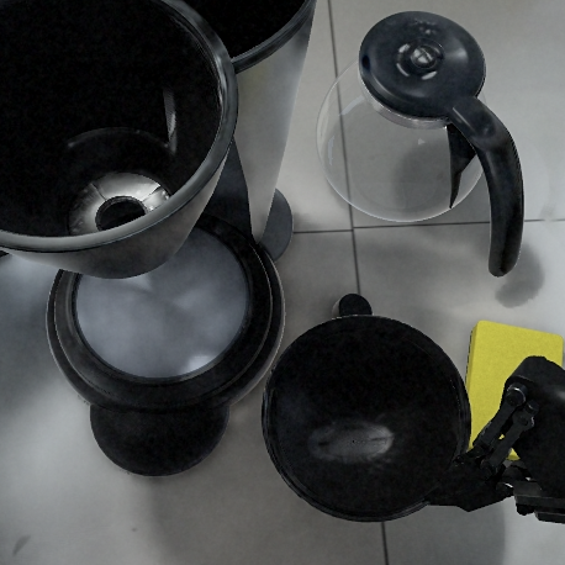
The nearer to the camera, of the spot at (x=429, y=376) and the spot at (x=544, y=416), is the spot at (x=544, y=416).
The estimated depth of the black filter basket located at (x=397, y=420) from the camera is 49.1 cm.
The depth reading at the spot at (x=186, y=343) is 53.5 cm.
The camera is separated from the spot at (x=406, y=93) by 50.8 cm.
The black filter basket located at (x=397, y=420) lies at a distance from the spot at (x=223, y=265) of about 18.6 cm.
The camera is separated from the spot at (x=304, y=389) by 47.0 cm.
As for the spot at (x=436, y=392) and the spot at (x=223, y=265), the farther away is the spot at (x=223, y=265).
